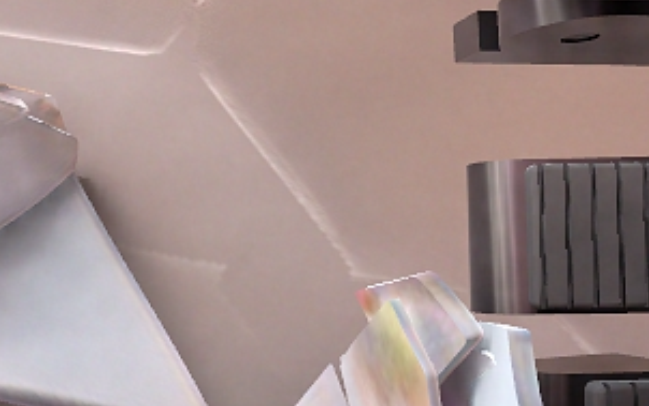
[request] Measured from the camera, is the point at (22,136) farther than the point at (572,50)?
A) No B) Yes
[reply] B)
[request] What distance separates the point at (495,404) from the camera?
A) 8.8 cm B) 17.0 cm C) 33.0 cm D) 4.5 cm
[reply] A)
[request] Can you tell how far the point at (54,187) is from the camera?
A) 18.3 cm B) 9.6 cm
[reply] A)
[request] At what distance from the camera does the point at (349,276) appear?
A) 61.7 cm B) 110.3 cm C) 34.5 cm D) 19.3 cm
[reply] D)
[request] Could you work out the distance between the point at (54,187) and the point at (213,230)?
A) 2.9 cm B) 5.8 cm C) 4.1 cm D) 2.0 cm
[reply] C)
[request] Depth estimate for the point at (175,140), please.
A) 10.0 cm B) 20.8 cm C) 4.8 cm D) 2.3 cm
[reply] B)
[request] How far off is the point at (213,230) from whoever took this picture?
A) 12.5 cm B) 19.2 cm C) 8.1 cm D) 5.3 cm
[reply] B)
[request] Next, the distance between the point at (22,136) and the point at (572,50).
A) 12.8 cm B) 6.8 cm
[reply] A)
